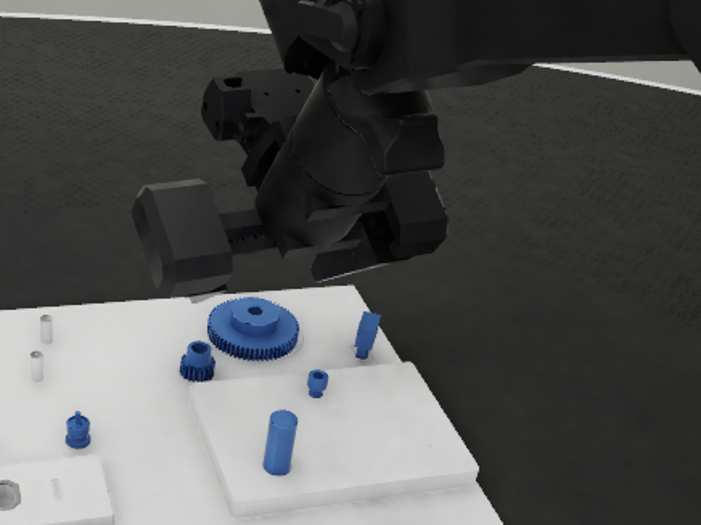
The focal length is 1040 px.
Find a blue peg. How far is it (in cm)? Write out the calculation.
Position in the image: (278, 426)
Opposite edges: (275, 474), (285, 409)
Size in pixels = sqrt((285 - 275)^2 + (474 - 409)^2) = 66 px
Physical size ≈ 3.8 cm
Distance from the camera = focal length * physical size / size in pixels = 1040 * 3.8 / 66 = 59.9 cm
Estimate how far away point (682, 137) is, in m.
1.078
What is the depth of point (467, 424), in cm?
67.2
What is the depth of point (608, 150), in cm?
102.9
